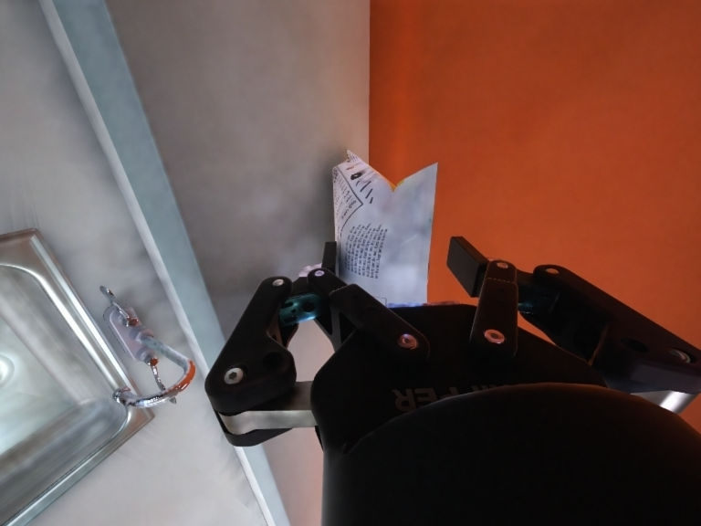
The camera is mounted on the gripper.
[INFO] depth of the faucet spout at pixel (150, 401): 0.368 m
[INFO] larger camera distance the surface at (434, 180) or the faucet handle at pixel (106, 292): The faucet handle at pixel (106, 292)
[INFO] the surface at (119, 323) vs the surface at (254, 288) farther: The surface at (119, 323)
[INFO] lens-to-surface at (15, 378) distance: 0.474 m
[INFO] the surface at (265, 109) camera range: 0.114 m
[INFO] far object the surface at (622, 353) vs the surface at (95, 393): The surface at (95, 393)
